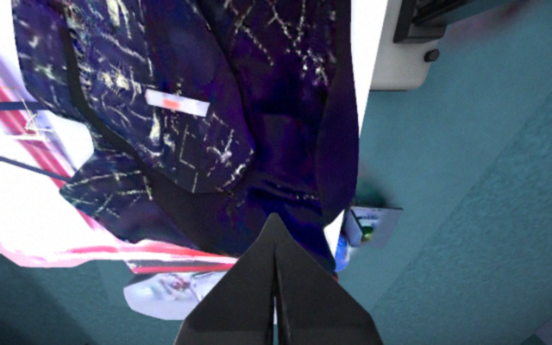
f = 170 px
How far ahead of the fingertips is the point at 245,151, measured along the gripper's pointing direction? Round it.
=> Around 10 centimeters to go.
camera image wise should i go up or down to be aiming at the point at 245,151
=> Up, in the camera frame.
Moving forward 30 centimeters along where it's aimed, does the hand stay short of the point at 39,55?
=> No
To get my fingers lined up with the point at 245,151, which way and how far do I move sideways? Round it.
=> Approximately 3 centimeters left.
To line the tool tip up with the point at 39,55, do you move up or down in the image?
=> Camera frame says up.
